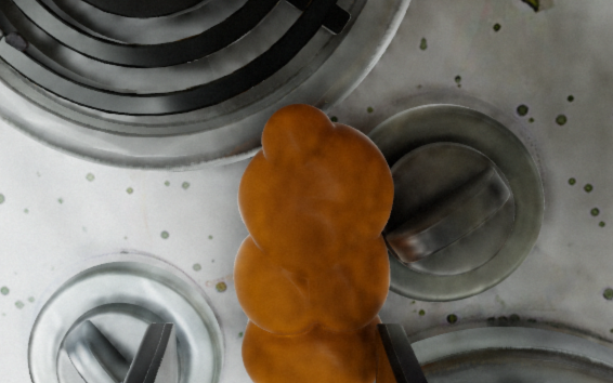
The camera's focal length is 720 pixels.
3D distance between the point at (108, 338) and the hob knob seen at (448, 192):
9.6 centimetres
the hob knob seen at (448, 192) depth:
18.4 centimetres
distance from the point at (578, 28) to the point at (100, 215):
13.5 centimetres
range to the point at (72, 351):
18.3 centimetres
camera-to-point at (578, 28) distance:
18.7 centimetres
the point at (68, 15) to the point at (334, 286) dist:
9.2 centimetres
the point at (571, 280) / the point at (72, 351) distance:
13.4 centimetres
